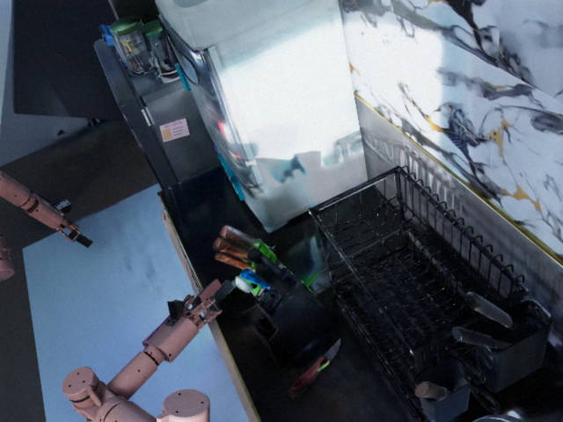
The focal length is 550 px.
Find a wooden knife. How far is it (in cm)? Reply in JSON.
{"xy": [218, 257], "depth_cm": 115.3}
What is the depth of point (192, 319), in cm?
107.2
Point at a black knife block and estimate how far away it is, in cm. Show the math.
Pixel: (294, 330)
Opposite edges: (259, 340), (311, 292)
Apparent span = √((311 - 259)² + (340 - 292)²) = 71 px
Actual span ≈ 16.1 cm
Depth = focal length × actual span / apparent span = 550 × 16.1 / 71 = 124.7 cm
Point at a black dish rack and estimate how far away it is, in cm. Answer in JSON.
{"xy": [517, 283], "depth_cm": 91.3}
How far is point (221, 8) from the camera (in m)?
1.11
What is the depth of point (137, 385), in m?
1.00
